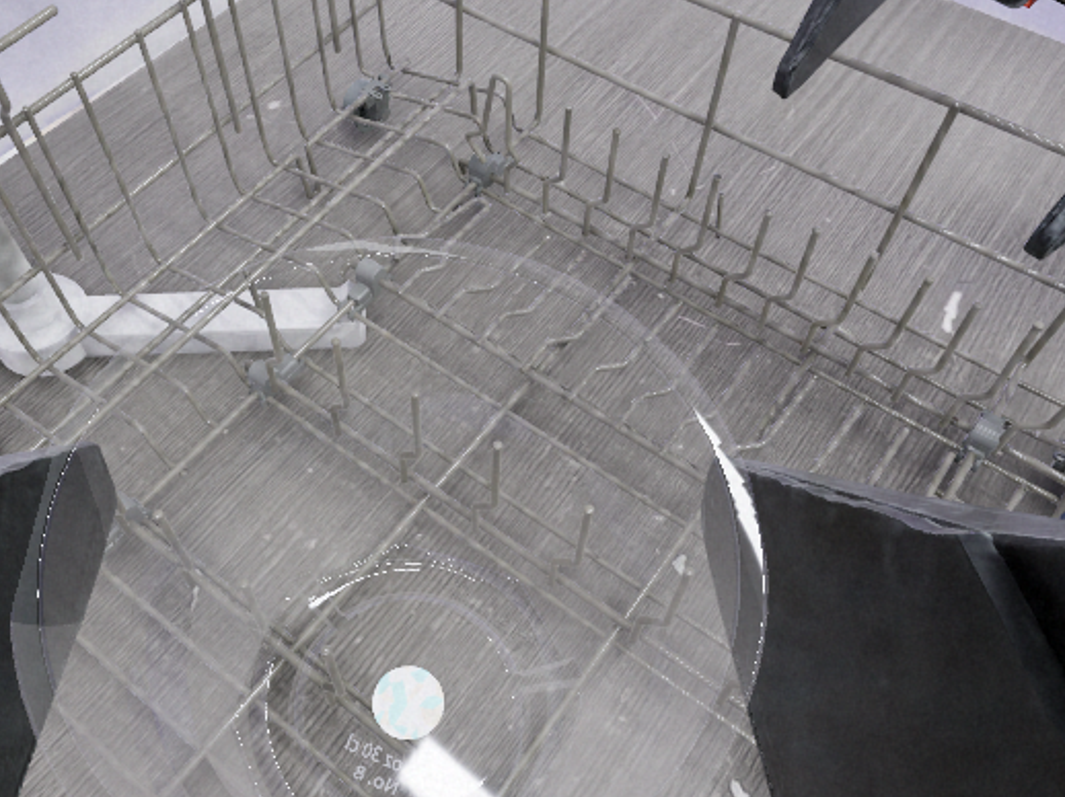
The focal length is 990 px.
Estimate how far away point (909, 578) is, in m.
0.08
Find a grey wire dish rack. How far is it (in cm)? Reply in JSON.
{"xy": [371, 109], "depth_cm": 65.0}
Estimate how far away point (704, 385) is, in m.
0.55
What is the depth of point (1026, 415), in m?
0.54
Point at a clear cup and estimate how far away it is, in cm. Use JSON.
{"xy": [482, 463], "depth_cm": 16.2}
